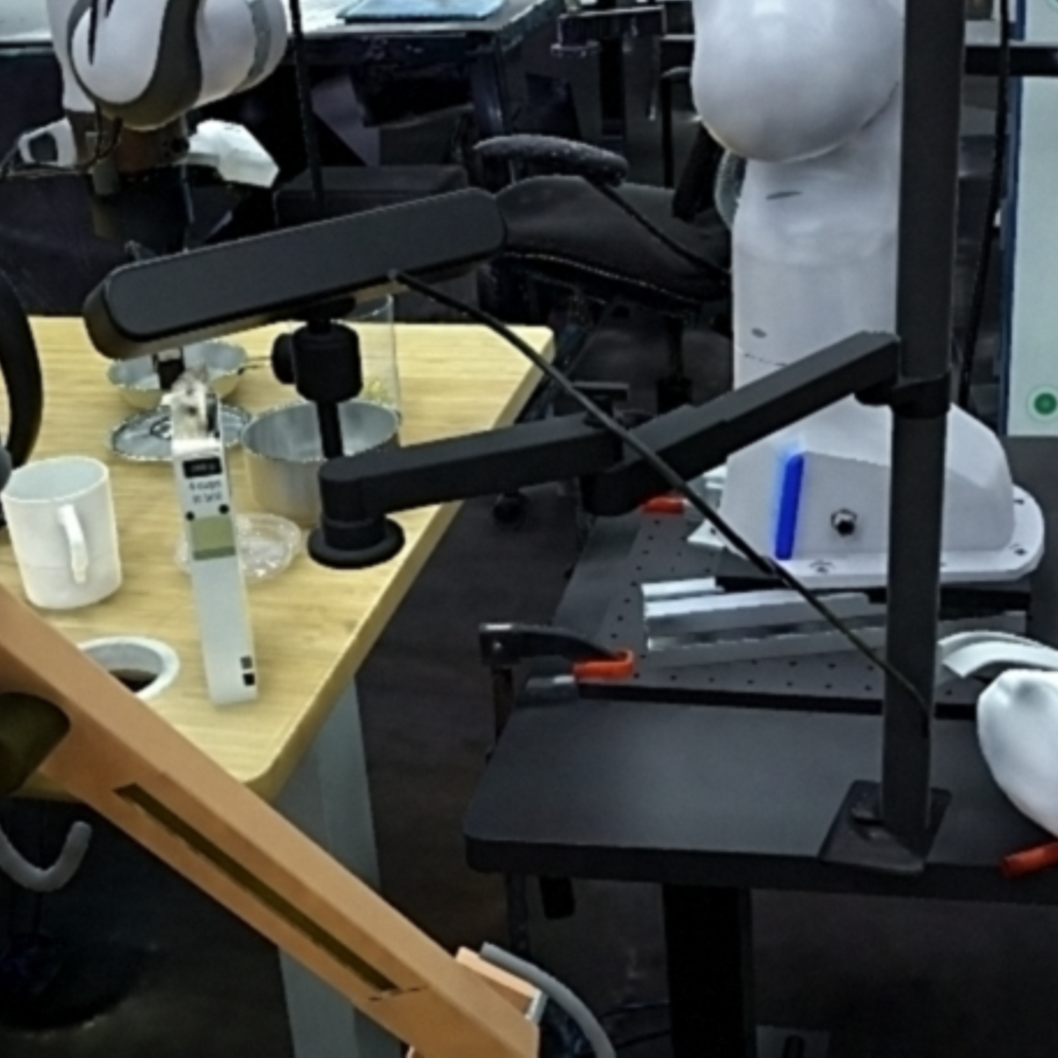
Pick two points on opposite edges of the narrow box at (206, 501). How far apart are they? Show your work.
True size ≈ 20.2 cm
Edge pixels: (184, 372), (240, 700)
Size in the image = √((240 − 184)² + (700 − 372)²) = 333 px
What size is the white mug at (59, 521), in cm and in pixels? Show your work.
True size ≈ 10.7 cm
Edge pixels: (50, 458), (72, 608)
Size in the image = √((72 − 50)² + (608 − 458)²) = 152 px
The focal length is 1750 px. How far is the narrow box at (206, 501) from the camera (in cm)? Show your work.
Depth = focal length × true size ÷ size in the image = 1750 × 20.2 ÷ 333 = 106.2 cm
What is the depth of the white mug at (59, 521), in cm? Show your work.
Depth = focal length × true size ÷ size in the image = 1750 × 10.7 ÷ 152 = 123.2 cm
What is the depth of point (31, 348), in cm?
121.9
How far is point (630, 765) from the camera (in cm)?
109.6
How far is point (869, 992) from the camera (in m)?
1.866
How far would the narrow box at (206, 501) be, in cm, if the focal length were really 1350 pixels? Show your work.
Depth = focal length × true size ÷ size in the image = 1350 × 20.2 ÷ 333 = 81.9 cm
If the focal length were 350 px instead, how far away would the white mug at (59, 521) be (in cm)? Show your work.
Depth = focal length × true size ÷ size in the image = 350 × 10.7 ÷ 152 = 24.6 cm
